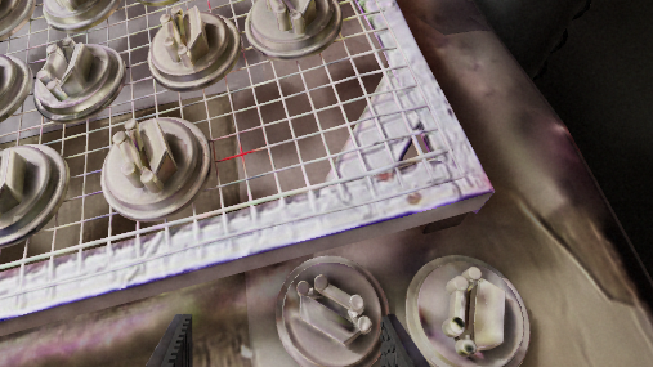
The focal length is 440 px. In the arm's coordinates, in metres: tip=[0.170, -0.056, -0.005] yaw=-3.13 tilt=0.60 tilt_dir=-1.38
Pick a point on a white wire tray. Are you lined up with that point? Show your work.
White wire tray: pixel (138, 267)
Spot straight below the gripper: (298, 351)
Offset right in the image: about -0.079 m
Offset up in the image: about 0.038 m
Image right, in the arm's axes = (cos(yaw), sin(yaw)) = (cos(-3.13), sin(-3.13)) = (-1.000, -0.012)
Image up, in the arm's axes = (-sin(yaw), cos(yaw)) = (0.012, -1.000)
Move = offset right * image right + offset up * image up = -0.079 * (-1.000, -0.012) + 0.038 * (0.012, -1.000) = (0.079, -0.037) m
New position = tip + move = (0.170, -0.056) + (0.079, -0.037) = (0.249, -0.093) m
Distance to move = sqrt(0.079^2 + (-0.037)^2) = 0.087 m
Lined up (within 0.02 m)? 0.087 >= 0.02, so no
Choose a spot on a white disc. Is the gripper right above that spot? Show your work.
White disc: pixel (182, 165)
Spot straight below the gripper: (298, 351)
Offset right in the image: about -0.057 m
Offset up in the image: about 0.090 m
Image right, in the arm's axes = (cos(yaw), sin(yaw)) = (cos(-3.13), sin(-3.13)) = (-1.000, -0.012)
Image up, in the arm's axes = (-sin(yaw), cos(yaw)) = (0.012, -1.000)
Move = offset right * image right + offset up * image up = -0.057 * (-1.000, -0.012) + 0.090 * (0.012, -1.000) = (0.058, -0.089) m
New position = tip + move = (0.170, -0.056) + (0.058, -0.089) = (0.228, -0.145) m
Distance to move = sqrt(0.058^2 + (-0.089)^2) = 0.106 m
Lined up (within 0.02 m)? 0.106 >= 0.02, so no
